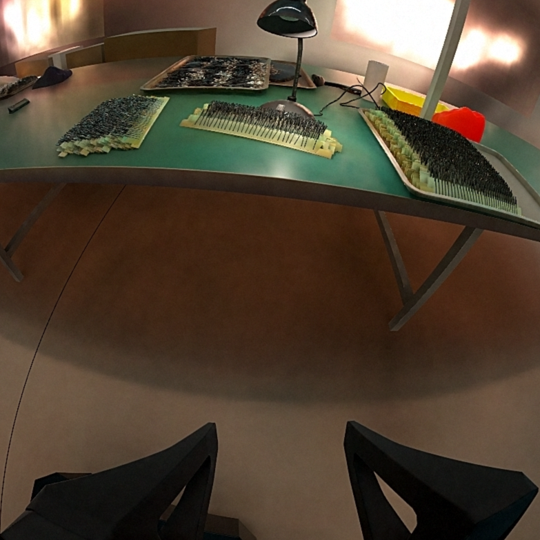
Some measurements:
**Question:** With depth held fixed, what translation aligns the gripper with the point at (x=304, y=189), in centimeters? Use signs: + is right and up.
**Answer:** 4.7, 15.3

**Question:** The gripper needs to line up with the point at (x=187, y=155); what side-to-side move does that take, in centimeters? Positive means right.
**Answer:** -14.9

**Question:** In the wrist camera image, does the gripper need to move up or down to point straight at the point at (x=325, y=165)?
**Answer:** up

**Question:** if the hand moves 63 centimeters straight ahead, does it still fall short of the point at (x=304, y=189)
**Answer:** No

